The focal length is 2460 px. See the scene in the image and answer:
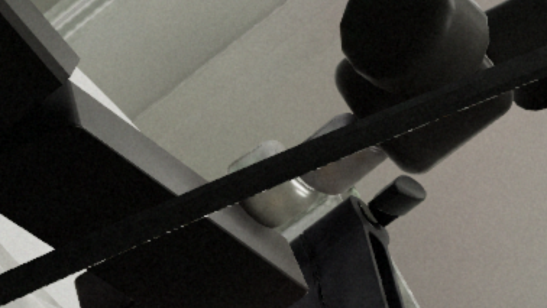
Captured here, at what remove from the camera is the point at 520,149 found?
8.502ft

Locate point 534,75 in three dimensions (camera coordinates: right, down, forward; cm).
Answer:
(4.4, -1.3, 41.4)

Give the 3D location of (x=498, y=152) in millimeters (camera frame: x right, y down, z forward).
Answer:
(238, -2, 2604)

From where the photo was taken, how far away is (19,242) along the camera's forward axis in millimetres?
1307

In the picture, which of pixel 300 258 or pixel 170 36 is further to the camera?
pixel 170 36

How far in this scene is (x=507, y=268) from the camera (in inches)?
100.14

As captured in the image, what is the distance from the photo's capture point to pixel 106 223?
456 mm

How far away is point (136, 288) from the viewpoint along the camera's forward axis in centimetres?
47.3

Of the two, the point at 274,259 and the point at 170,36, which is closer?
the point at 274,259

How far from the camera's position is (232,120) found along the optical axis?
2.813 meters

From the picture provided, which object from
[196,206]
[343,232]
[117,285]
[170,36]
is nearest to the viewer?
[196,206]

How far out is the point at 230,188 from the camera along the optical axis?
400 millimetres

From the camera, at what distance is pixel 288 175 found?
1.321 ft

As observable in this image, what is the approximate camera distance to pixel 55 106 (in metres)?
0.442

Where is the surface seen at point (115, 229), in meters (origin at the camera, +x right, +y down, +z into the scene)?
(-0.026, 0.012, 0.398)

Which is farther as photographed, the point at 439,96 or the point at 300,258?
the point at 300,258

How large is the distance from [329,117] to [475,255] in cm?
27.1

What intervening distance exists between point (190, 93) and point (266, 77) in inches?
3.73

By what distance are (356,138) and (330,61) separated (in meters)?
2.370

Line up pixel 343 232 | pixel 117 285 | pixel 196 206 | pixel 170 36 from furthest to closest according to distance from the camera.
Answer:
pixel 170 36
pixel 343 232
pixel 117 285
pixel 196 206

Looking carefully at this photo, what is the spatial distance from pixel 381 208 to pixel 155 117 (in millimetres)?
1786

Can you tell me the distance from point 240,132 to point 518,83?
94.07 inches

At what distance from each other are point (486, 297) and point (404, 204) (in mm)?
1576
